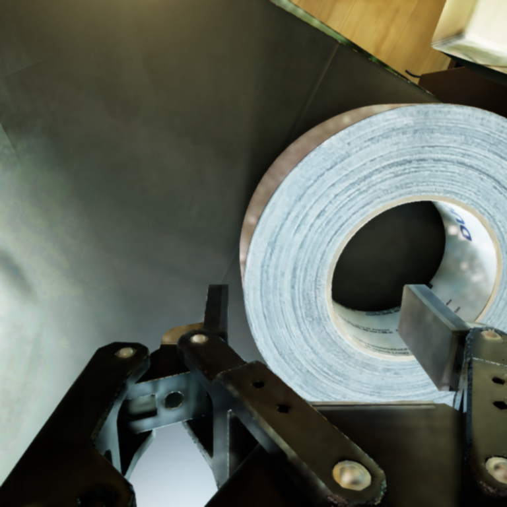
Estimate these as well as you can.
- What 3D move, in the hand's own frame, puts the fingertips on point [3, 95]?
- Left 138 mm, up 78 mm and forward 67 mm
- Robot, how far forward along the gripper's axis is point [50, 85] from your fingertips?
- Approx. 68 mm
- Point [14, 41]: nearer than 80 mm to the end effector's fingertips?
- No
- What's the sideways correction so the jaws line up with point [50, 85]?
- Left 116 mm
